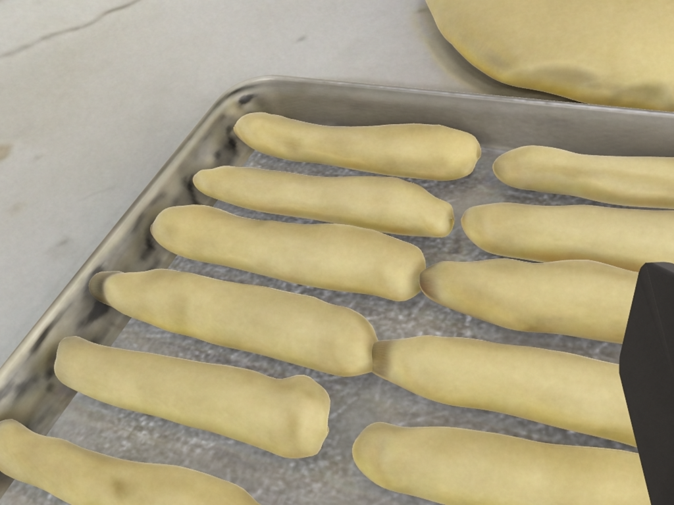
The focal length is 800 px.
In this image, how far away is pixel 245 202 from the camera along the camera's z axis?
0.425m

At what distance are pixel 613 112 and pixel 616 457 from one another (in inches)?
8.16

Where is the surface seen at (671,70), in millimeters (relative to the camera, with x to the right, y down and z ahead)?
(178, -97, 428)

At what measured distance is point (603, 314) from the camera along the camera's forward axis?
1.032 ft

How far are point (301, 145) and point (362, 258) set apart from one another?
106mm

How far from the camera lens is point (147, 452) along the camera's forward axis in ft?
1.130

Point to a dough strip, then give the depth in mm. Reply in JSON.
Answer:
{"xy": [260, 398], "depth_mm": 311}

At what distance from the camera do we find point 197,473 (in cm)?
29.5

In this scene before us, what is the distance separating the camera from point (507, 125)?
43.8cm

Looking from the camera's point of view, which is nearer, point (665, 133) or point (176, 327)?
point (176, 327)

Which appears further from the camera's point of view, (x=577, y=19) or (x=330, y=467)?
(x=577, y=19)

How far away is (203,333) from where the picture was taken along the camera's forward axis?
36.1 cm

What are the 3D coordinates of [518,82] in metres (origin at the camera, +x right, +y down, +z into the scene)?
(0.110, -0.103, 0.485)

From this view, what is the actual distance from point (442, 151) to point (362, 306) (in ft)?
0.307

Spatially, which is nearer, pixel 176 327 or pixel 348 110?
pixel 176 327

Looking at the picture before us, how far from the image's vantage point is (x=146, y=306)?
37.3 cm

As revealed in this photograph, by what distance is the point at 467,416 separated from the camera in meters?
0.329
